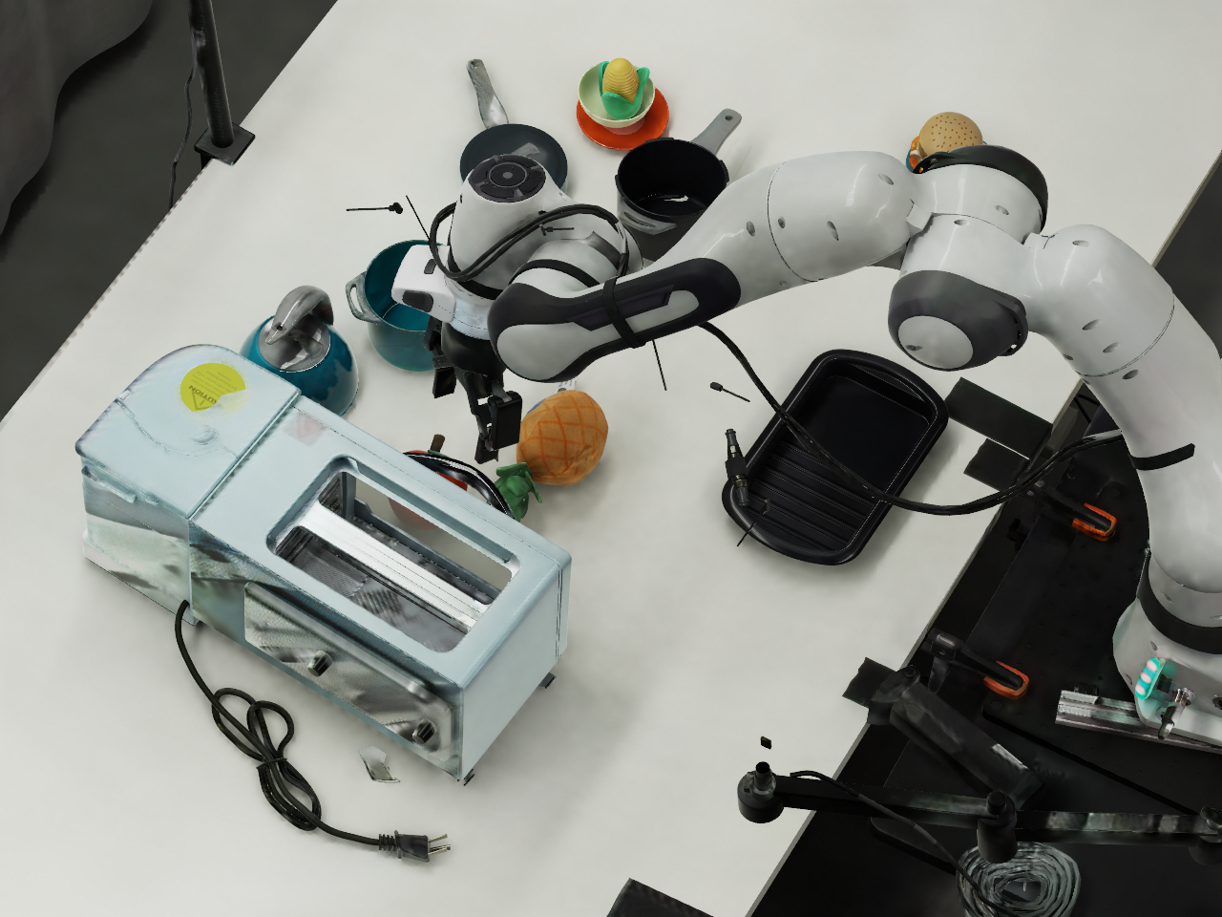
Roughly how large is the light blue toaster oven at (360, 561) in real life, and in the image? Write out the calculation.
Actual span ≈ 50.1 cm
Opposite edges: (103, 411), (556, 676)
Span in pixels = √((556 − 103)² + (676 − 411)²) = 525 px
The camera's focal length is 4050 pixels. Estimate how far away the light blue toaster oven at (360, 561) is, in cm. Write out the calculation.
Depth = focal length × actual span ÷ span in pixels = 4050 × 50.1 ÷ 525 = 386.5 cm
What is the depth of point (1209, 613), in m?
3.766
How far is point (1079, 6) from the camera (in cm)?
442.7
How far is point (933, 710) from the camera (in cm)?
389.7
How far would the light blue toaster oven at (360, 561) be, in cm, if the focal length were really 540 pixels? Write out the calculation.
Depth = focal length × actual span ÷ span in pixels = 540 × 50.1 ÷ 525 = 51.5 cm
